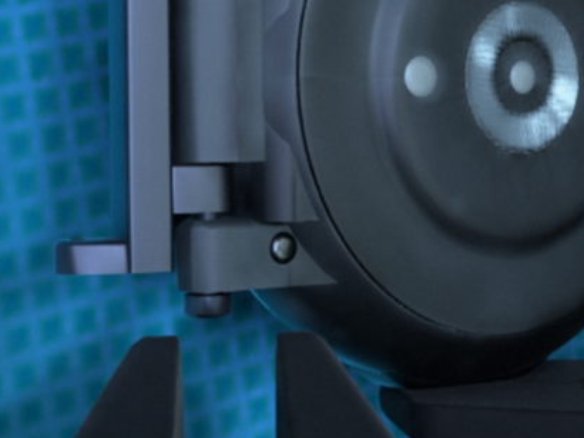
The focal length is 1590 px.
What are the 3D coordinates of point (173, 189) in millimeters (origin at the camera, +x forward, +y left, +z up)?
(108, 8, 2)

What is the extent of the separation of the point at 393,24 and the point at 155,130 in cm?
1.9

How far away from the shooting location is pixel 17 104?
0.421ft

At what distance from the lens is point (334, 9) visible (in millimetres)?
110

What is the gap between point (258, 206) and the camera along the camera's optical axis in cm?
11.0

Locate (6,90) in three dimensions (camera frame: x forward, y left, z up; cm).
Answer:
(12.8, 2.3, 1.0)

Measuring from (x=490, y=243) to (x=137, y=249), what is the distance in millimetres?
28

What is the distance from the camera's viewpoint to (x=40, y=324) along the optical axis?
131 mm

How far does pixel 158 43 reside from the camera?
4.19 inches

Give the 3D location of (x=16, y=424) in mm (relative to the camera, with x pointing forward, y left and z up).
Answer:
(130, 22, -17)

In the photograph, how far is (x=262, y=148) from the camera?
4.31 inches

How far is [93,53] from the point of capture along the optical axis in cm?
13.2

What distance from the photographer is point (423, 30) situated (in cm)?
11.3

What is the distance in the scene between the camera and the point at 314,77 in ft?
0.360
